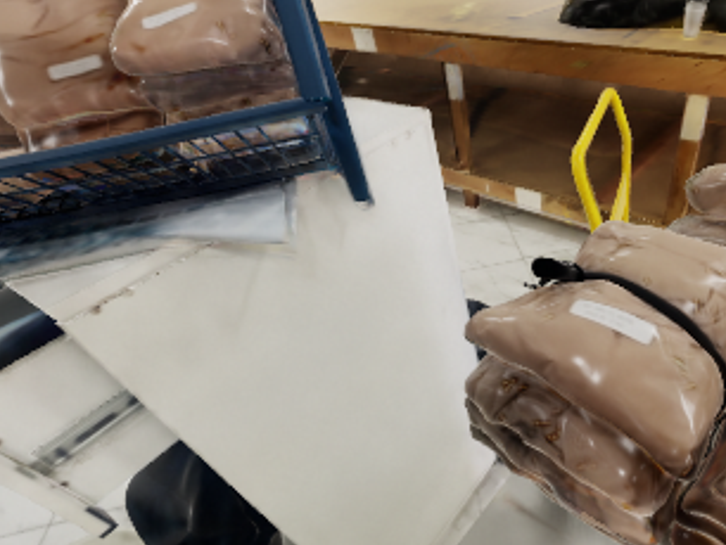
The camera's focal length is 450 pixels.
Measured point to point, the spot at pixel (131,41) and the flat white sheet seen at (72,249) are 210 mm apart.
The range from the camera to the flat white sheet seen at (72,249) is 573 mm.
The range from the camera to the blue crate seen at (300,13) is 435 mm.
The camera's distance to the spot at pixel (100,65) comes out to 548 mm.
